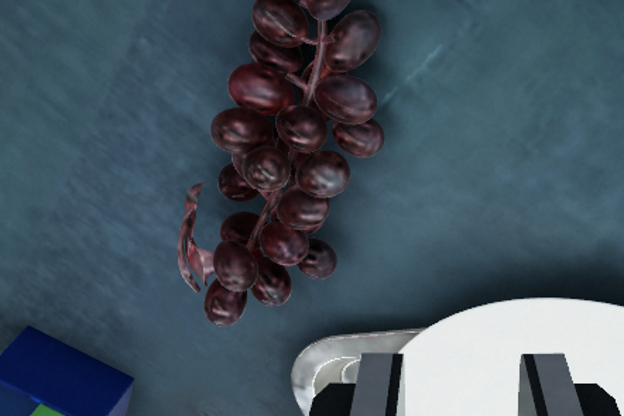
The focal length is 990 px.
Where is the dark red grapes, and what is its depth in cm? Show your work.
Location: (256, 86)
Opposite edges: (210, 130), (350, 180)
Size in the image = sqrt((350 - 210)^2 + (180 - 130)^2) = 149 px
Real size ≈ 5.4 cm
Depth = focal length * real size / size in the image = 990 * 5.4 / 149 = 35.9 cm
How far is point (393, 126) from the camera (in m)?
0.390
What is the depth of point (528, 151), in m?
0.380
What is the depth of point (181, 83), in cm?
40.6
